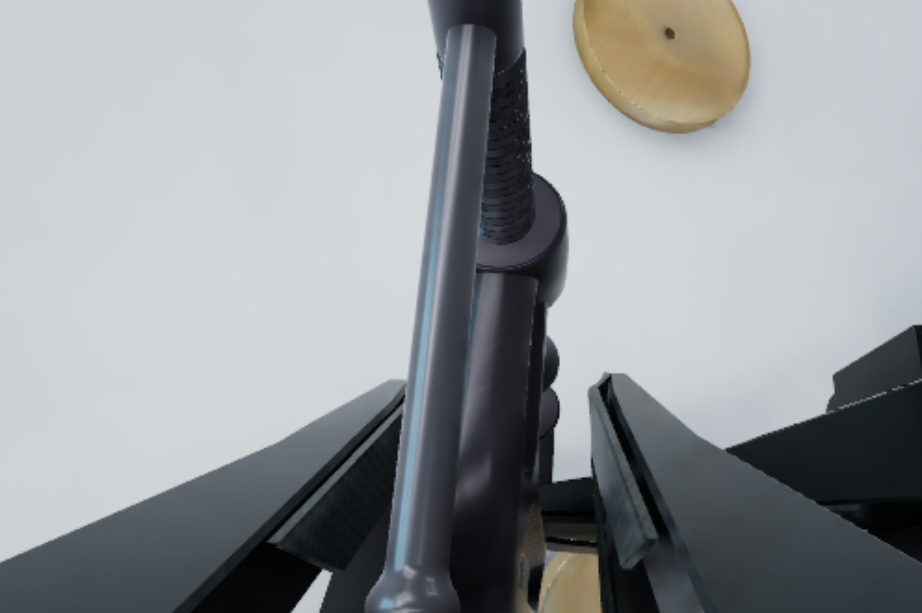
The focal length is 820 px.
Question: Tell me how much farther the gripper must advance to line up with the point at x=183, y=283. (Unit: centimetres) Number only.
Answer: 15.2

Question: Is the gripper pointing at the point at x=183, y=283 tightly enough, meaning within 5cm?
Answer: No.

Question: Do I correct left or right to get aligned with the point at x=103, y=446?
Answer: left

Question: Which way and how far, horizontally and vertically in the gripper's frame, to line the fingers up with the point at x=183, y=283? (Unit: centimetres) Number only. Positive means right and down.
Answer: [-12.3, +5.0]

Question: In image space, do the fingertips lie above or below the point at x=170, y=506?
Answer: Above.

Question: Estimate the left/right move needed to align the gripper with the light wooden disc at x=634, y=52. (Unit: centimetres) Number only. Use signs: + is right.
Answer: +3.9

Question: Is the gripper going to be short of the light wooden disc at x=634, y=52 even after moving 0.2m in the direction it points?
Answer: Yes.

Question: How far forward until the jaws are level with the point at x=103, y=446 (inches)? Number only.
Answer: 4.3

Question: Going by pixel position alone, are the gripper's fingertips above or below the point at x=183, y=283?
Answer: Below.

